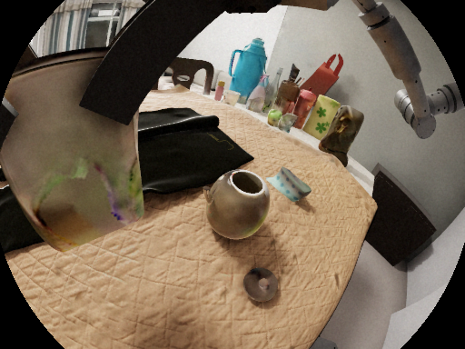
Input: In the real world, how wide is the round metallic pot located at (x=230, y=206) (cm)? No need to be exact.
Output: approx. 8 cm
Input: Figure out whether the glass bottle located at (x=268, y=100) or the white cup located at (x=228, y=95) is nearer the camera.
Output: the white cup
